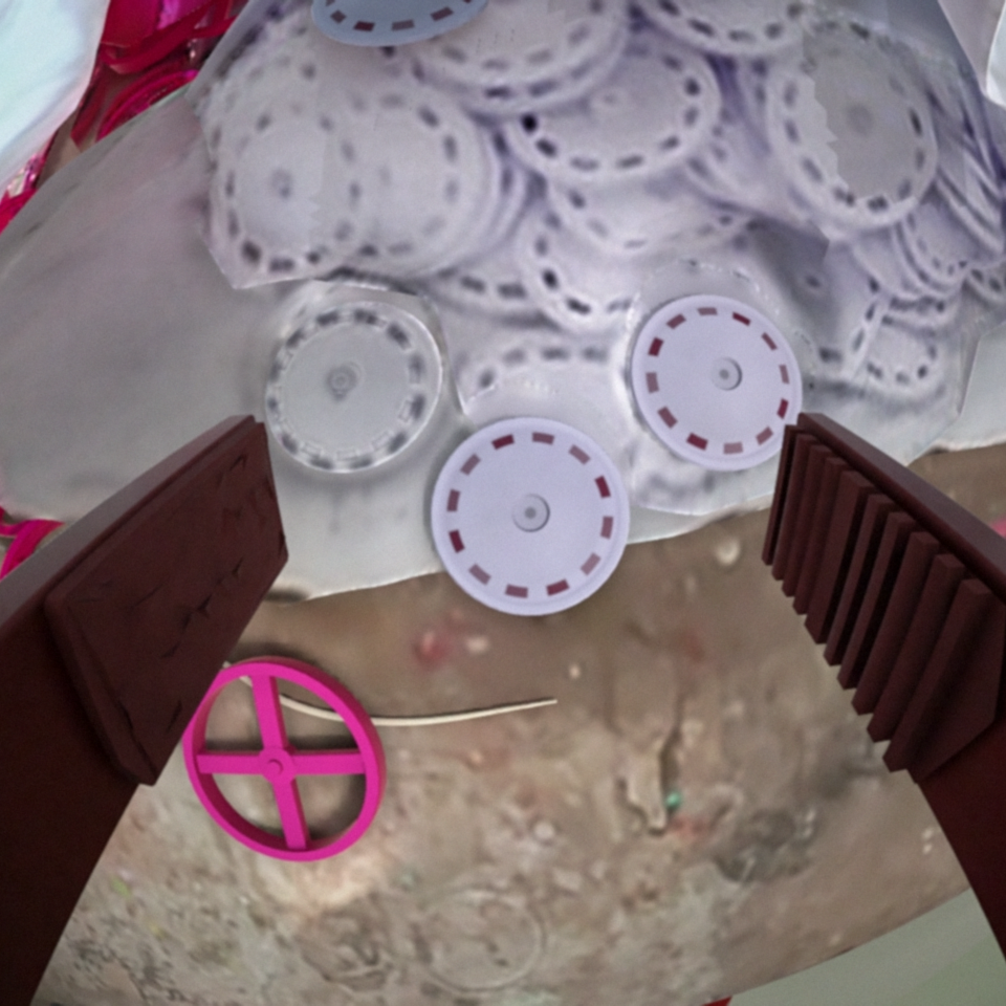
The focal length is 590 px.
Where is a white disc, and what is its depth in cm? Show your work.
Position in the image: (536, 508)
Endpoints: (430, 515), (629, 515)
Size in pixels = 629 - 430 = 199 px
Actual size ~ 5.2 cm
Depth = focal length * actual size / size in pixels = 590 * 5.2 / 199 = 15.4 cm
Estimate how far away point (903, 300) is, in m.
0.16
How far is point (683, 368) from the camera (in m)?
0.15
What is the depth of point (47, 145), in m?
0.17
